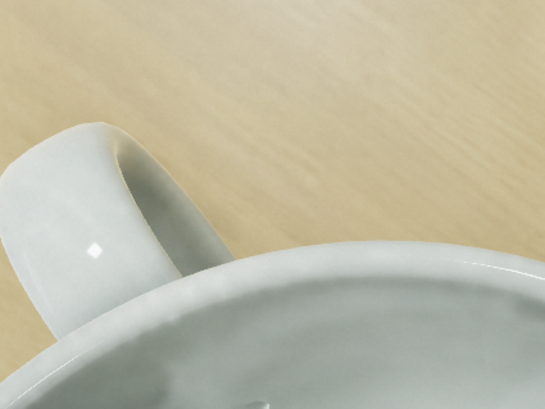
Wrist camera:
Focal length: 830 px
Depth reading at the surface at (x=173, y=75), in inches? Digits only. 7.1
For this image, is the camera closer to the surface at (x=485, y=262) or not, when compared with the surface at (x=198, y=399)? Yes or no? Yes
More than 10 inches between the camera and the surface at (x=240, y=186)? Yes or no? No
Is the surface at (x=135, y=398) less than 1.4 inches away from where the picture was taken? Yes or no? No
